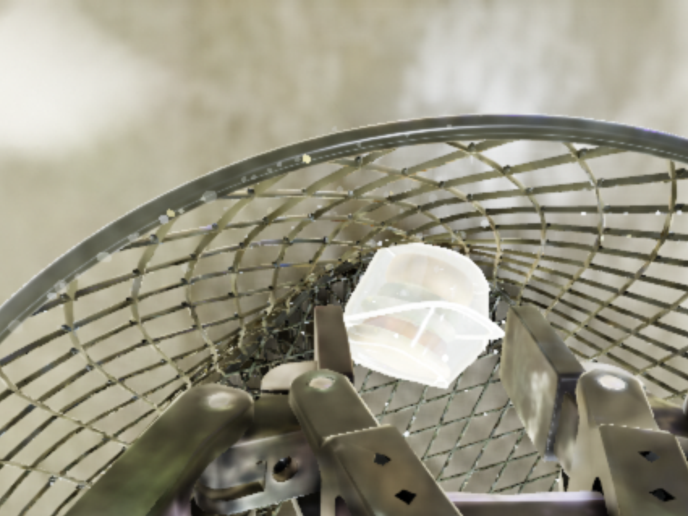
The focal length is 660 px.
Please estimate the fingertips' distance from the point at column 107, row 67.
Approximately 110 mm.
How far forward until the jaws are level with the point at column 400, row 81?
Still 33 mm.
Robot, how far up or down in your own frame do you need to shift to line up with the point at column 628, row 122?
The point at column 628, row 122 is 51 mm up.
if the hand moves 19 mm straight ahead, does it still fall short of the point at column 628, row 122
Yes.
Alignment to the point at column 400, row 81, two components please: lateral and vertical.
3 mm left and 62 mm up, then it's aligned.
Is the point at column 628, row 122 further left than the gripper is?
No.
